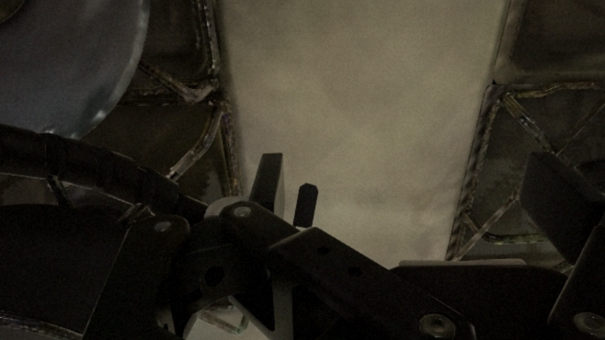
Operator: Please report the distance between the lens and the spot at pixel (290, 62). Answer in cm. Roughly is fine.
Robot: 27 cm
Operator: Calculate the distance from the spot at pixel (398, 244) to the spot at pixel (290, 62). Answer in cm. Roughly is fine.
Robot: 18 cm
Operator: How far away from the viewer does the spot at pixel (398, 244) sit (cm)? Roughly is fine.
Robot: 37 cm
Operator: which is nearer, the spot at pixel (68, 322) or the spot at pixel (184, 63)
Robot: the spot at pixel (68, 322)
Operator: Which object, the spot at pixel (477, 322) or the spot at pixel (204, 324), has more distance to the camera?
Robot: the spot at pixel (204, 324)
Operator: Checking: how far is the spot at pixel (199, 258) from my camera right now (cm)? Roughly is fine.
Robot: 11 cm
